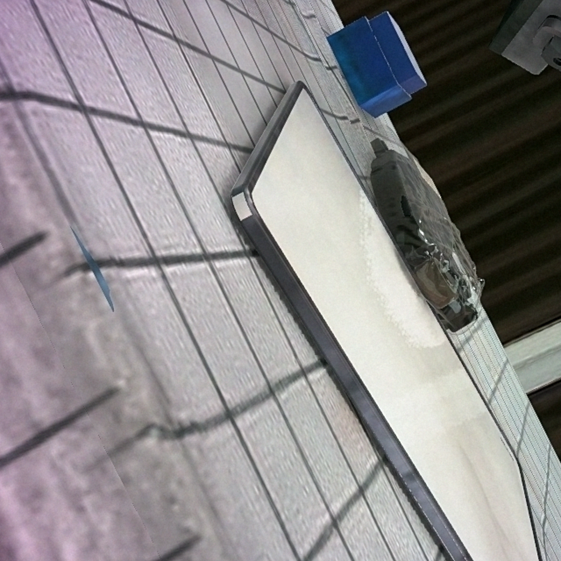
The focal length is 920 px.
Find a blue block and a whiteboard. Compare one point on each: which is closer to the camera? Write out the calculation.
Blue block: pixel (378, 48), depth ~ 74.2 cm
Whiteboard: pixel (328, 266), depth ~ 39.9 cm
Depths: 39.9 < 74.2
Closer to the camera: whiteboard
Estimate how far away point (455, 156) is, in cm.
122.9
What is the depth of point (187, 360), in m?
0.249
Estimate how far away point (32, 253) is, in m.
0.227
